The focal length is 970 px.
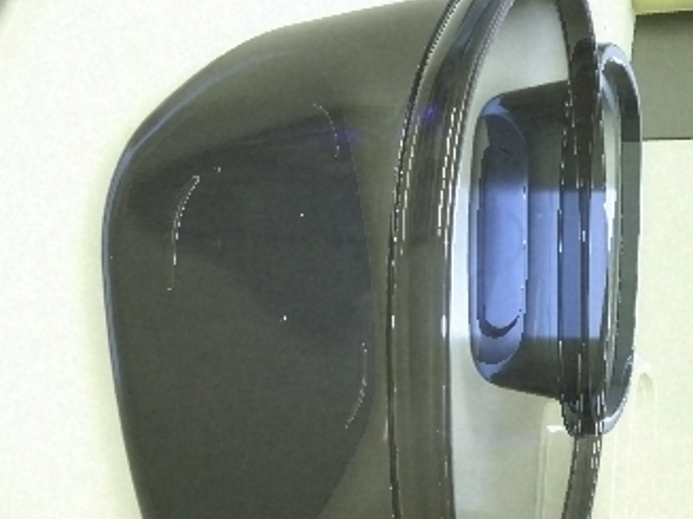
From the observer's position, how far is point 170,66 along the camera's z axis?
0.205 meters

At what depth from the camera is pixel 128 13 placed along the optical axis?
0.628 ft

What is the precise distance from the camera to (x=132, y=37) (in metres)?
0.193

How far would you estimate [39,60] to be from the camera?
168 mm

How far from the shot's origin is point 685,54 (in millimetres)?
908

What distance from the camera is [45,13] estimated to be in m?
0.170
